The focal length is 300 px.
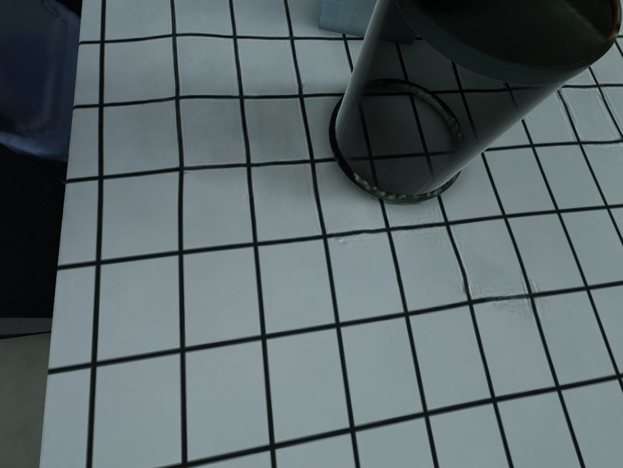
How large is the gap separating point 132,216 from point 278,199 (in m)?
0.079

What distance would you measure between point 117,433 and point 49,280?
0.748 feet

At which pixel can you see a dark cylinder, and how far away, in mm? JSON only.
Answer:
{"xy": [482, 61], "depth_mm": 91}

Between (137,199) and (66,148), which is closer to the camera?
(137,199)

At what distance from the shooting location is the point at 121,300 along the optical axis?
151 mm

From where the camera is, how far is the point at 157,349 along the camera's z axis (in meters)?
0.148

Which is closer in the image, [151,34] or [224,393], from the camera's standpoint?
[224,393]

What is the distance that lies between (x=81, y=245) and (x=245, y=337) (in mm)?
97

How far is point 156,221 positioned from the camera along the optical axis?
0.536 feet

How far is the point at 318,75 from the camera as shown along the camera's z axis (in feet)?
0.667

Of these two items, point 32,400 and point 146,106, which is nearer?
point 146,106

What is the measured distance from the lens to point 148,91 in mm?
184

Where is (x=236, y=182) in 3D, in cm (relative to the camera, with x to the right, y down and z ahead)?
(-4.3, -3.0, 17.5)

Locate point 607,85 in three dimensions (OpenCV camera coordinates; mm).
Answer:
(228, -115, 235)

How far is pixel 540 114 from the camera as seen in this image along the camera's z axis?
0.713ft

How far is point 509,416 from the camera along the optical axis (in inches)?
6.35

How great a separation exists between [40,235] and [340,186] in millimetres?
291

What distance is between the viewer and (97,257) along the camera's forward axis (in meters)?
0.155
